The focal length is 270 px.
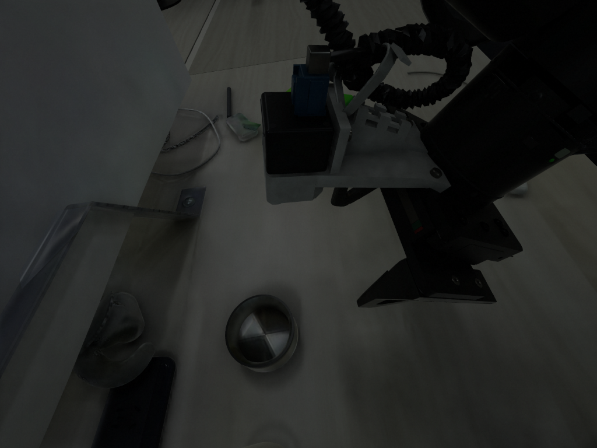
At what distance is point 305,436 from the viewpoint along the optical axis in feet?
0.81

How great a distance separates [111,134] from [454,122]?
0.31m

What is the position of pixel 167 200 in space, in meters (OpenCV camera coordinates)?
(-0.221, -0.039, 0.453)

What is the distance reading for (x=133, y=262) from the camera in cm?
38.7

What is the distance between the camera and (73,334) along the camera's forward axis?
0.706 feet

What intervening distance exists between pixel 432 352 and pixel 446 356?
0.042 feet

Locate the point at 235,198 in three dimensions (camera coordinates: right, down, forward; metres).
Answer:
(-0.102, -0.041, 0.435)

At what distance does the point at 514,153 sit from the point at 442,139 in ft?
0.10

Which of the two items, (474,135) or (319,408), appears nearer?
(474,135)

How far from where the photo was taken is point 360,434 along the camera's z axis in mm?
243

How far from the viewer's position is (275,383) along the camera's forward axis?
0.28 m

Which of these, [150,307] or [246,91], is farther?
[246,91]

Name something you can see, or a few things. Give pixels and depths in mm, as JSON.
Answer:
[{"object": "translucent flat case", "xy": [240, 131], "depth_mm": 518}]

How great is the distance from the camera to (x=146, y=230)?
42.0cm

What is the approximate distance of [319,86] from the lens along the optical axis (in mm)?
100

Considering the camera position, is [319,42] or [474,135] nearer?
[474,135]

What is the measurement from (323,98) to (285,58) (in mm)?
718

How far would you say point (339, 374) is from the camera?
272 mm
